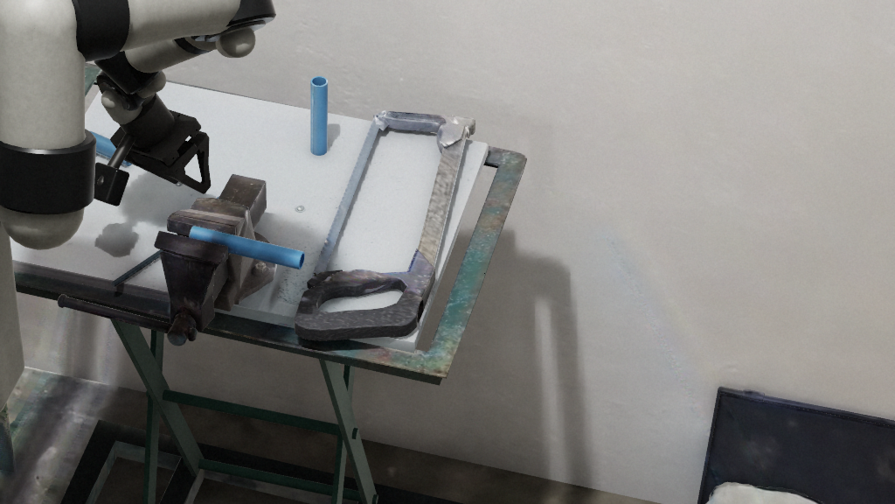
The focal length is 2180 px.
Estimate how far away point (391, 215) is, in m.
2.689
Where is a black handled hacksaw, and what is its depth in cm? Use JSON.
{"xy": [425, 255], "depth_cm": 260.7}
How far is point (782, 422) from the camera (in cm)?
317.7
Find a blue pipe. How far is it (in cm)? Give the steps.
Location: (274, 255)
Edge pixels: (189, 234), (304, 261)
Size in pixels = √((304 − 189)² + (261 − 234)²) = 118 px
Physical size ≈ 13.3 cm
Distance from the camera = focal length × physical size / size in pixels = 2180 × 13.3 / 118 = 245.7 cm
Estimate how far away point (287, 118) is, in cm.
282.4
